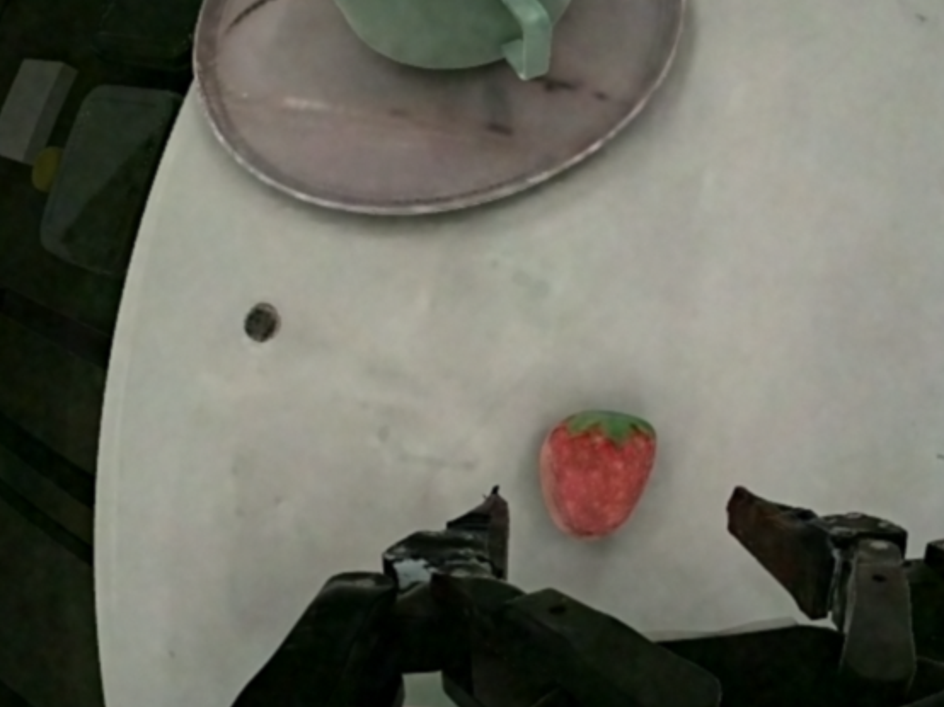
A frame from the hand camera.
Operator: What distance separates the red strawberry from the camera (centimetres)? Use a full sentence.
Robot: The camera is separated from the red strawberry by 21.2 cm.
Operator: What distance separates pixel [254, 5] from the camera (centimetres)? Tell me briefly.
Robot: The camera is separated from pixel [254, 5] by 22.8 cm.
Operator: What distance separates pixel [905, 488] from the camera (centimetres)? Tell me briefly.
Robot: The camera is separated from pixel [905, 488] by 26.1 cm.
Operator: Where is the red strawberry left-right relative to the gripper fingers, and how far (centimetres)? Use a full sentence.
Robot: Measured sideways from the fingers, the position of the red strawberry is 0.9 cm to the left.
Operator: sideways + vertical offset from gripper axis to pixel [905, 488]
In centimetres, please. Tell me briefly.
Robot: You'd move 19.0 cm to the right and 2.3 cm down.
